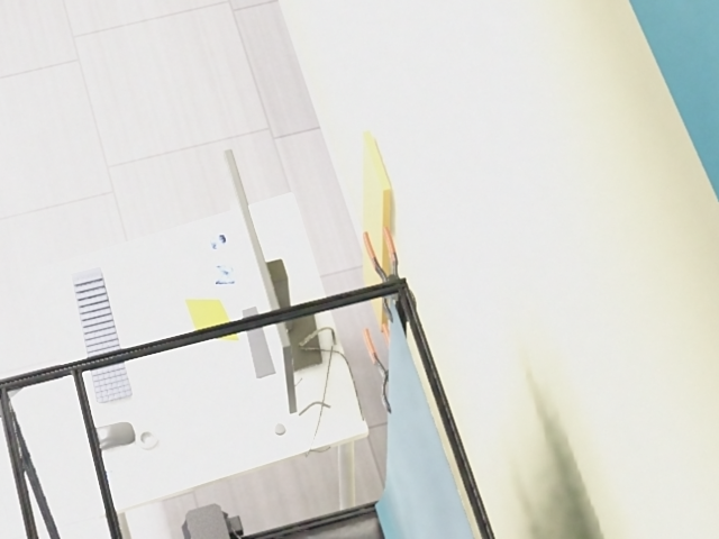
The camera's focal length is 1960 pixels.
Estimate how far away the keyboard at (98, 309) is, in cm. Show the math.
Actual span: about 8.2 cm
Endpoints: (77, 314), (111, 307)
Span in the image = sqrt((111 - 77)^2 + (314 - 307)^2) = 35 px
Distance from the camera = focal length * actual span / span in the image = 1960 * 8.2 / 35 = 459.2 cm
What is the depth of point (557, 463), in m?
3.812
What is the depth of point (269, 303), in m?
4.346
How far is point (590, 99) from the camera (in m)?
2.948
